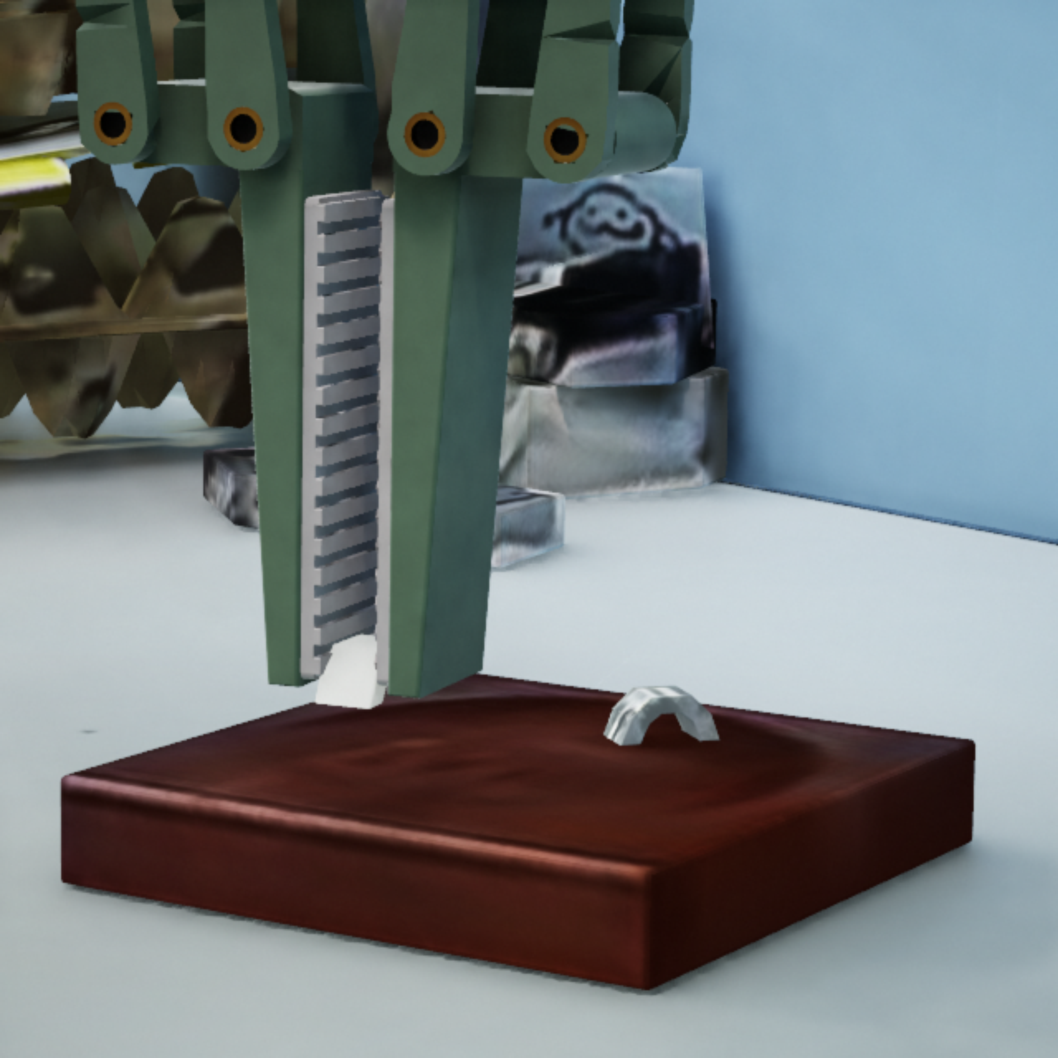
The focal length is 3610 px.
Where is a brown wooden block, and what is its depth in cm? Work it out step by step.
Location: (503, 848)
Edges: (89, 768), (895, 876)
Size in the image = √((895 - 89)² + (876 - 768)²) = 813 px
Real size ≈ 12.1 cm
Distance from the camera = focal length × real size / size in the image = 3610 × 12.1 / 813 = 53.7 cm
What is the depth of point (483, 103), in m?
0.480
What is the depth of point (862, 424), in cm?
92.0
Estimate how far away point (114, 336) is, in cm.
98.1
